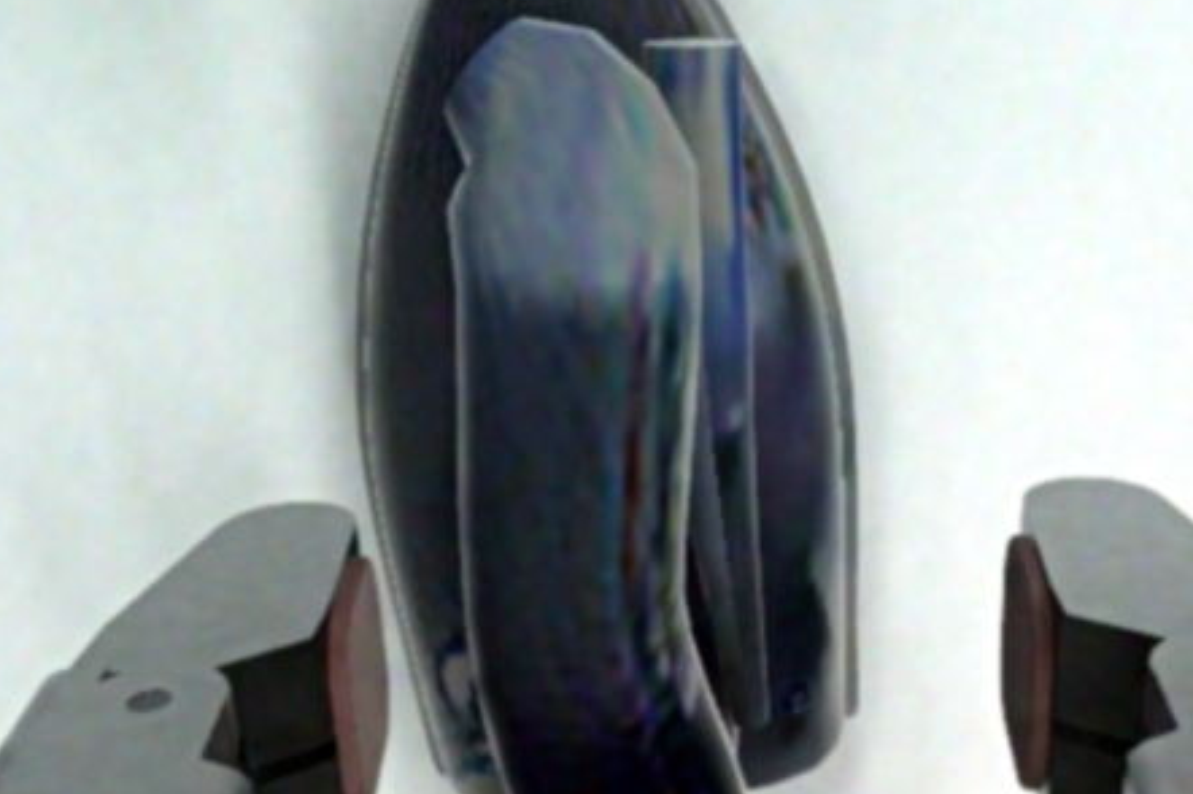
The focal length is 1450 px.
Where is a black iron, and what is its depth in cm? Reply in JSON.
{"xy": [619, 184], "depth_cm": 17.2}
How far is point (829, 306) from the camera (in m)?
0.293
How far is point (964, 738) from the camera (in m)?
0.336
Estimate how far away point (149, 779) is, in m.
0.148
